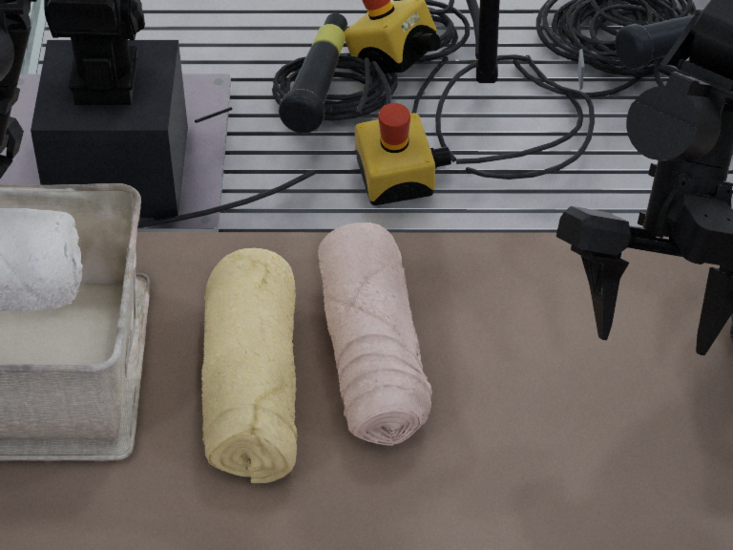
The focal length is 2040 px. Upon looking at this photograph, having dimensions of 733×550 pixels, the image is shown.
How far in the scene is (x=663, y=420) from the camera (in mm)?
1805

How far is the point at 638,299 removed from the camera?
190.3cm

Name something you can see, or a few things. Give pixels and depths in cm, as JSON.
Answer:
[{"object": "yellow rolled towel", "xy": [261, 416], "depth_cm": 171.8}, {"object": "pink rolled towel", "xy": [379, 295], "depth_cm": 180.7}]

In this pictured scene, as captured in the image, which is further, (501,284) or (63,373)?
(501,284)

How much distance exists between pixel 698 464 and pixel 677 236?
261 mm

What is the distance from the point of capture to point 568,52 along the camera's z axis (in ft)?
7.729

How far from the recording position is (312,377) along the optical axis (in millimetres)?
1844

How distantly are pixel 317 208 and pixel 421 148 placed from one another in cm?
13.0

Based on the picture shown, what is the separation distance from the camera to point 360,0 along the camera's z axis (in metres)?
2.424

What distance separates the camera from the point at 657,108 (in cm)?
155.8

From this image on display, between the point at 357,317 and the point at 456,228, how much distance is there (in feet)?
1.307

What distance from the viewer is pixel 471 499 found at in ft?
5.738

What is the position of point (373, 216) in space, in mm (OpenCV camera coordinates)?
(8, -63, 2181)

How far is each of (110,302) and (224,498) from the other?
0.817 feet

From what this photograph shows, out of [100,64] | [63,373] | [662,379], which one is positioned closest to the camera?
[63,373]

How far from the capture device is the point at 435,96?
2.311 m

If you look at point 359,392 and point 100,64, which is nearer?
point 359,392

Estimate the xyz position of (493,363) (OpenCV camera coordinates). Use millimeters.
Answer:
(116, 80, 1852)
